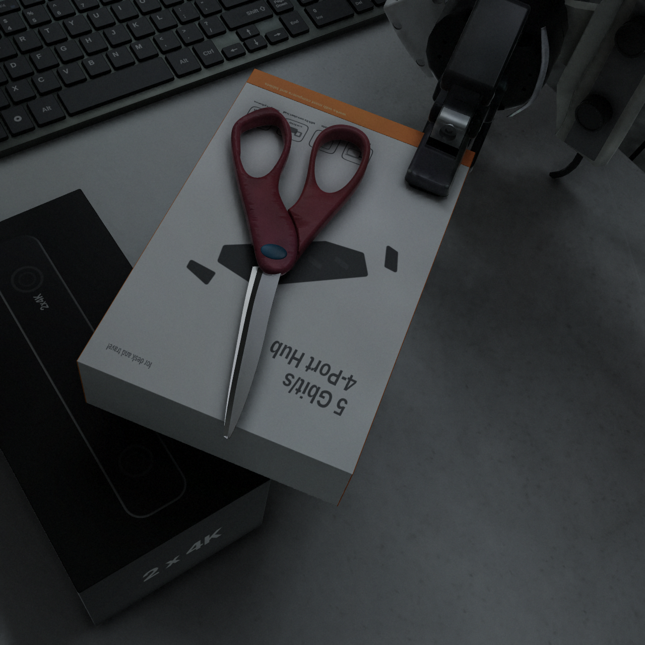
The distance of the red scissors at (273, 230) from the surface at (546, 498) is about 24 cm.
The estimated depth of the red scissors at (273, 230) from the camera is 41 cm.
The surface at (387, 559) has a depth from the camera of 49 cm.
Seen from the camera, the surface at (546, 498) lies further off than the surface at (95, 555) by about 12 cm.
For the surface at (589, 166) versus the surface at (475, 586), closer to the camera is the surface at (475, 586).
